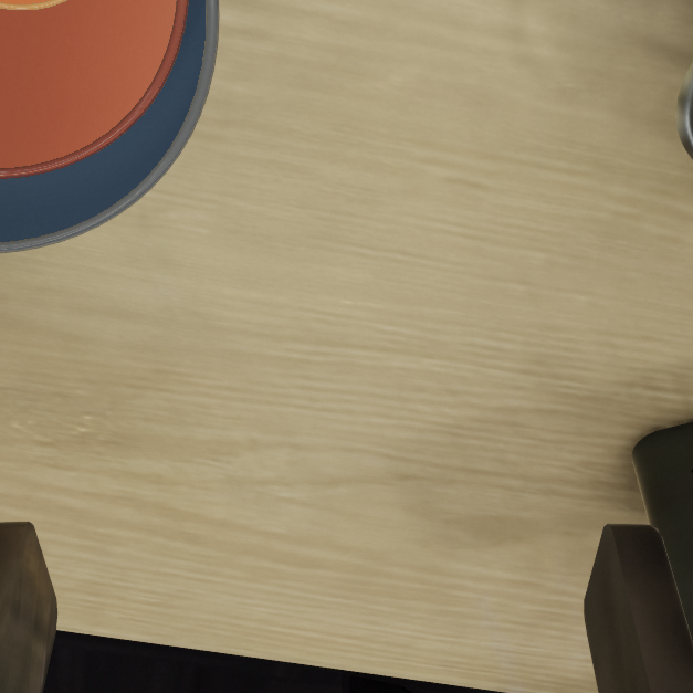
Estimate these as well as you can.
Q: How far off is the spot at (587, 422) from whoever took this picture?
(A) 9.5 cm
(B) 18.2 cm
(C) 66.3 cm
(D) 34.7 cm
A: (D)
Q: how far is the spot at (336, 274) from the spot at (641, 354) in real life
(A) 10.3 cm
(B) 20.9 cm
(C) 5.1 cm
A: (A)
Q: So is the spot at (658, 576) further from the camera than 20 cm, would you say?
(A) No
(B) Yes
A: (A)
